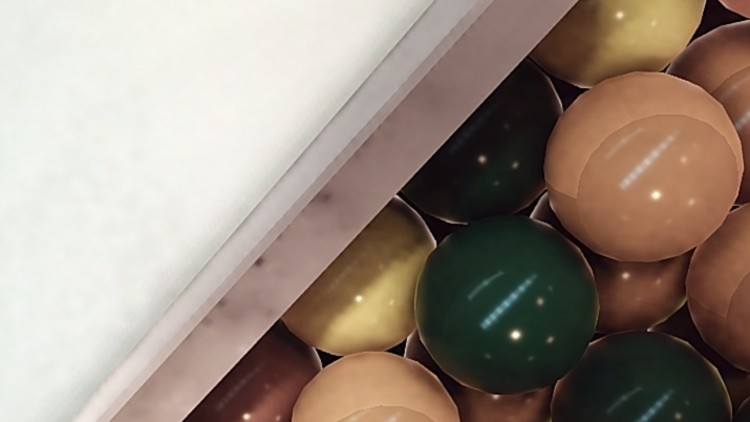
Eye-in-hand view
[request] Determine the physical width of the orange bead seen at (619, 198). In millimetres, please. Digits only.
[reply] 17
